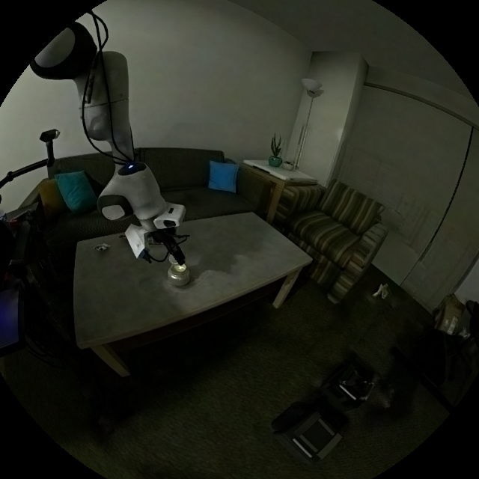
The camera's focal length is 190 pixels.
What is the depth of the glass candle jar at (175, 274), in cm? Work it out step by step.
Physical size ≈ 8.0 cm
Edge pixels: (167, 274), (189, 274)
Size in pixels = 189 - 167 = 22 px
Distance from the camera = focal length × physical size / size in pixels = 190 × 8.0 / 22 = 69.1 cm
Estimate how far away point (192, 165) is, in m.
1.520
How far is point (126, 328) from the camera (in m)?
0.460
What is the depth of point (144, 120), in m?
1.218
